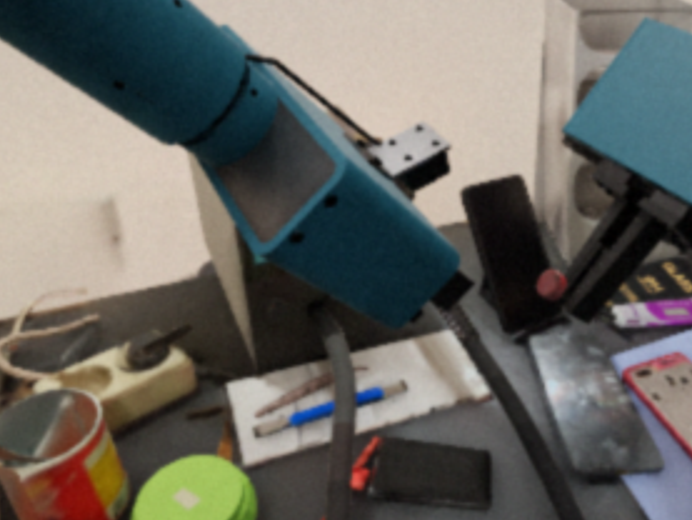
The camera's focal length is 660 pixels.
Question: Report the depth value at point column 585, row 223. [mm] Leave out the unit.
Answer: 686

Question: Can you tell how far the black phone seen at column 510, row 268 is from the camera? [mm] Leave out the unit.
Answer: 637

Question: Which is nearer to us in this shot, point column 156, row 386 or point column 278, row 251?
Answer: point column 278, row 251

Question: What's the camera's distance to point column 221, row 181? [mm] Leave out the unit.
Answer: 269

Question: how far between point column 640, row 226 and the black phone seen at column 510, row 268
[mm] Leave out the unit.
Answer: 305

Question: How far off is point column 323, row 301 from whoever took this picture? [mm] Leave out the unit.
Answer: 597

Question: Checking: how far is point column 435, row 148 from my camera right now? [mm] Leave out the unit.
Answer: 317

